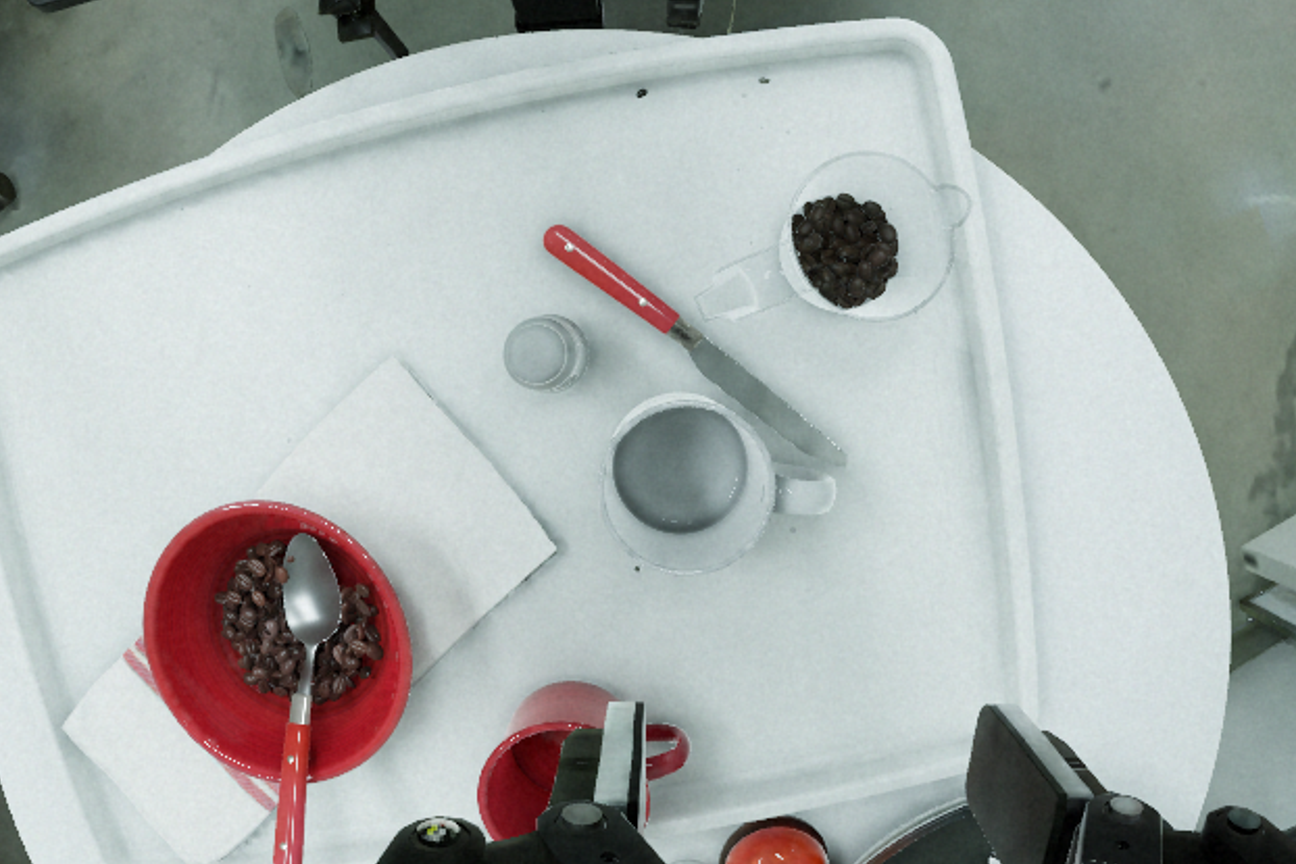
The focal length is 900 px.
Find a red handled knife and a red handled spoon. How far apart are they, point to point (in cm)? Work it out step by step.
Red handled knife: at (717, 359), depth ≈ 48.8 cm
Red handled spoon: at (321, 598), depth ≈ 49.8 cm
Gap across the image ≈ 26.3 cm
Depth gap = 49.8 − 48.8 = 1.0 cm
Straight-line distance = √(gap across the image² + depth gap²) = √(26.3² + 1.0²) = 26.3 cm
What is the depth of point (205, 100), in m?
1.112
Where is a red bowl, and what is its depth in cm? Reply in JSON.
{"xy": [180, 648], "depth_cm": 47.5}
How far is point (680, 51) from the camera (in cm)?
43.3
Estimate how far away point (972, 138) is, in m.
1.152
